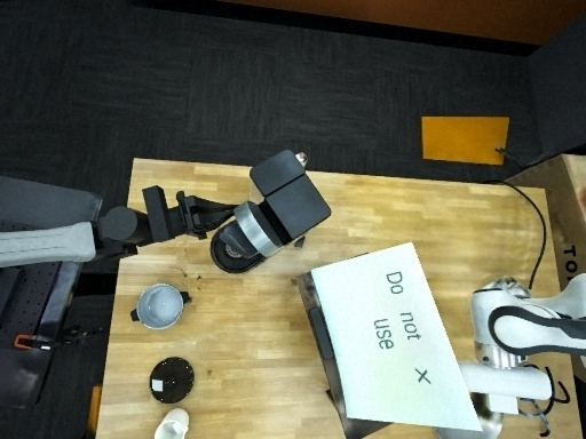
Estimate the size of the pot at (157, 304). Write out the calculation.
Physical size ≈ 12.5 cm
Endpoints: (140, 295), (179, 317)
Size in pixels = √((179 - 140)² + (317 - 295)²) = 45 px
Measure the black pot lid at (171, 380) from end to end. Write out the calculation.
Physical size ≈ 12.1 cm
Endpoints: (156, 365), (186, 395)
Size in pixels = √((186 - 156)² + (395 - 365)²) = 42 px
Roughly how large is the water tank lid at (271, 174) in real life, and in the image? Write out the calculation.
Physical size ≈ 12.2 cm
Endpoints: (255, 184), (297, 159)
Size in pixels = √((297 - 255)² + (184 - 159)²) = 49 px
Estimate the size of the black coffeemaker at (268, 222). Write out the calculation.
Physical size ≈ 29.3 cm
Endpoints: (213, 259), (317, 190)
Size in pixels = √((317 - 213)² + (259 - 190)²) = 125 px
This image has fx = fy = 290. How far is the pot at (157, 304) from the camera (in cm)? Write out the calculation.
Distance from the camera = focal length · physical size / size in pixels = 290 · 12.5 / 45 = 80.6 cm
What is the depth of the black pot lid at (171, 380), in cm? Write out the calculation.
Distance from the camera = focal length · physical size / size in pixels = 290 · 12.1 / 42 = 83.5 cm
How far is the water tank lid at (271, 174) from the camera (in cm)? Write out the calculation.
Distance from the camera = focal length · physical size / size in pixels = 290 · 12.2 / 49 = 72.2 cm
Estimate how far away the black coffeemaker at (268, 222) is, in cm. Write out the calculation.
Distance from the camera = focal length · physical size / size in pixels = 290 · 29.3 / 125 = 68.0 cm
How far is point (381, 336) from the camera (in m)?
0.63
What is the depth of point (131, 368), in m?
0.83
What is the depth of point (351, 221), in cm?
102.6
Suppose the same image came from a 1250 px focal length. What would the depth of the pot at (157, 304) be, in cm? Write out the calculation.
Distance from the camera = focal length · physical size / size in pixels = 1250 · 12.5 / 45 = 347.2 cm
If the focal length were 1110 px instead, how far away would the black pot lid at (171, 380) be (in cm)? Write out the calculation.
Distance from the camera = focal length · physical size / size in pixels = 1110 · 12.1 / 42 = 319.8 cm
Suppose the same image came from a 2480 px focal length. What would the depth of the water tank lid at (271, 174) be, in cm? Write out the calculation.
Distance from the camera = focal length · physical size / size in pixels = 2480 · 12.2 / 49 = 617.5 cm
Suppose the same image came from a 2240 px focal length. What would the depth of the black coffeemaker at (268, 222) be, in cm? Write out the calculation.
Distance from the camera = focal length · physical size / size in pixels = 2240 · 29.3 / 125 = 525.1 cm
